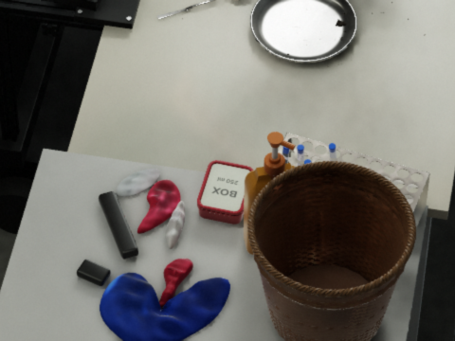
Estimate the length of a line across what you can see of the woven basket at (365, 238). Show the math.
True size ~ 25.9 cm
Edges: (252, 251), (412, 251)
Size in pixels = 412 - 252 = 160 px
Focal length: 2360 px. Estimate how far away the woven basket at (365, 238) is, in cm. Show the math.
Distance = focal length * true size / size in pixels = 2360 * 25.9 / 160 = 382.0 cm
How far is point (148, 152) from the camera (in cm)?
425.7
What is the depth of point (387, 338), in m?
4.005
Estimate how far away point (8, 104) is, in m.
4.818
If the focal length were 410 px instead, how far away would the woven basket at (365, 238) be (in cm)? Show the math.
Distance = focal length * true size / size in pixels = 410 * 25.9 / 160 = 66.4 cm
